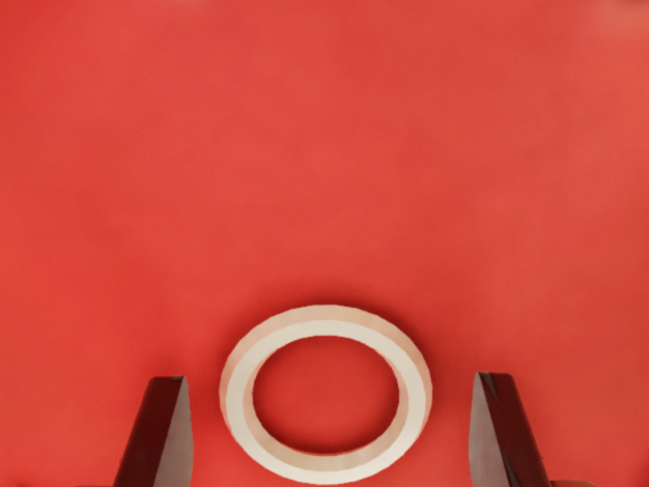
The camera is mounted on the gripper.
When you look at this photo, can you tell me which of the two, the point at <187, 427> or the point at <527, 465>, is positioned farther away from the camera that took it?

point at <187, 427>

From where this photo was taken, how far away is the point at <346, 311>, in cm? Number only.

15.5

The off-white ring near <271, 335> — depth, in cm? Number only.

15.5

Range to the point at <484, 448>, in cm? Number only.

14.4

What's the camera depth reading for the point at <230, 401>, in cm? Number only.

16.1

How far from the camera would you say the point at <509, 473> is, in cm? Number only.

12.6

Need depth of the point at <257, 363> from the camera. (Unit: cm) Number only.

15.8

